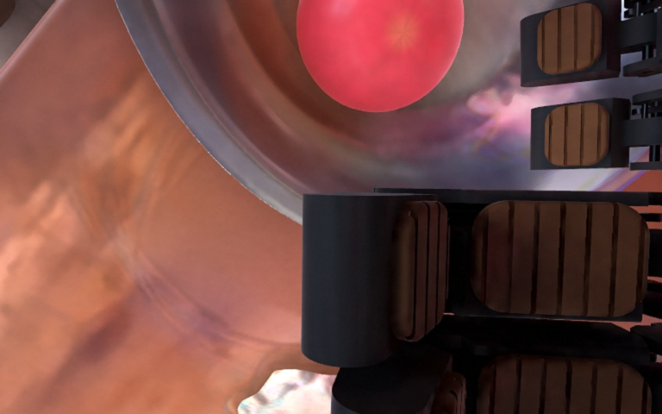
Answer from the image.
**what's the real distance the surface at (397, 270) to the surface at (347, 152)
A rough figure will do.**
The distance is about 14 cm.

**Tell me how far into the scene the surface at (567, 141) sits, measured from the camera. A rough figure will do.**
The depth is 12 cm.

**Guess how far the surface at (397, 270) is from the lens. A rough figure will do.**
That's 5 cm.

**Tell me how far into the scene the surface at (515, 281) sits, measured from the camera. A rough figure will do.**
Depth: 6 cm.

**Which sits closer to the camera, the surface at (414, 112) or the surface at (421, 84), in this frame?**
That's the surface at (421, 84).

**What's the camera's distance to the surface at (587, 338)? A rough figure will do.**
Approximately 7 cm.

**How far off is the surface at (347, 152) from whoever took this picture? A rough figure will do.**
I'd estimate 18 cm.

